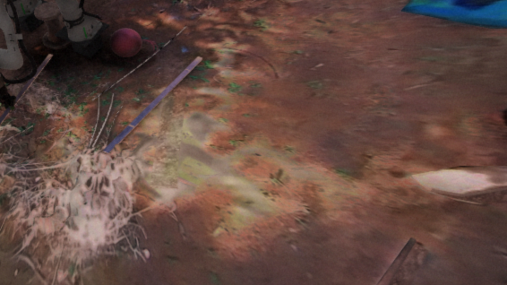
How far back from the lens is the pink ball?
Approx. 254 cm.
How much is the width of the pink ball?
Approx. 19 cm.
